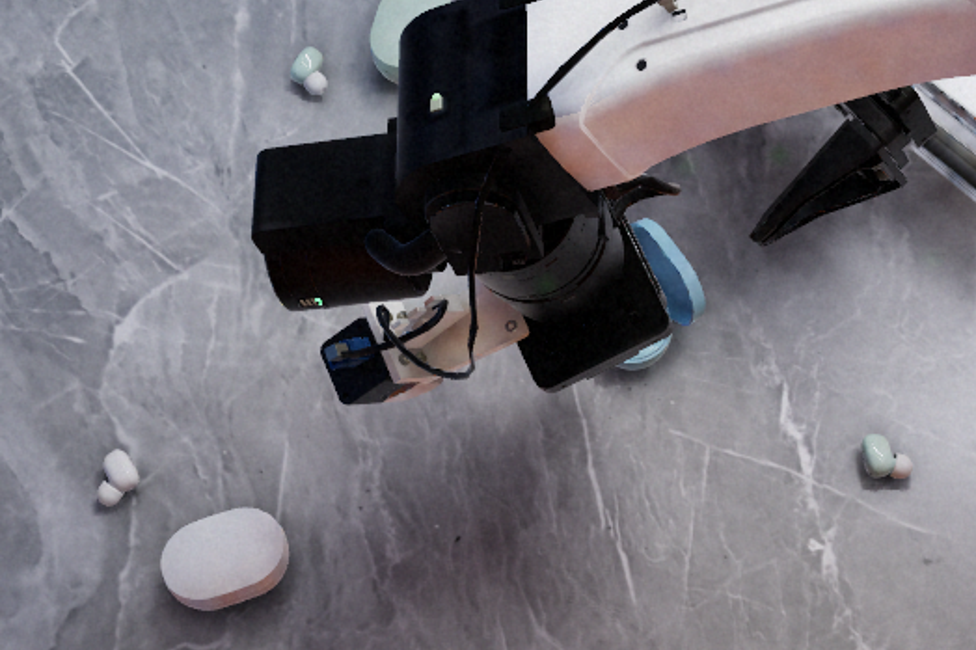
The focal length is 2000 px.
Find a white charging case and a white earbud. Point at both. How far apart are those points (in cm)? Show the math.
White charging case: pixel (246, 565), depth ≈ 93.9 cm
White earbud: pixel (114, 460), depth ≈ 98.1 cm
Gap in the image plane ≈ 8.5 cm
Depth gap = 98.1 − 93.9 = 4.2 cm
Distance = √(gap in the image plane² + depth gap²) = √(8.5² + 4.2²) = 9.5 cm
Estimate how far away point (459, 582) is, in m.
0.959
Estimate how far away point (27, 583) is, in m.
0.968
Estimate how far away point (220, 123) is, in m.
1.089
